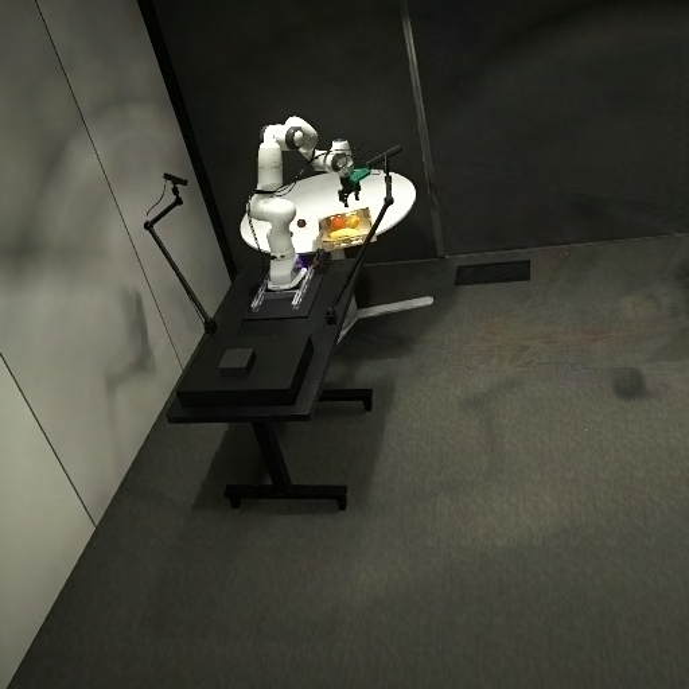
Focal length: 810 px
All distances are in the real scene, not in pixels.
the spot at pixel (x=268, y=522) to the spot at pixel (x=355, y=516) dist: 0.4 m
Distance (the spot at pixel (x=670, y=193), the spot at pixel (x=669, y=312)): 0.9 m
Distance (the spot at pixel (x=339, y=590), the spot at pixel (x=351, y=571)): 0.1 m
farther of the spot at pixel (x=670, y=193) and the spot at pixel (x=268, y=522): the spot at pixel (x=670, y=193)
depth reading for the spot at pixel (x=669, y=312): 4.4 m
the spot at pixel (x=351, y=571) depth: 3.4 m
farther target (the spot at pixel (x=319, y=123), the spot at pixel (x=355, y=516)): the spot at pixel (x=319, y=123)
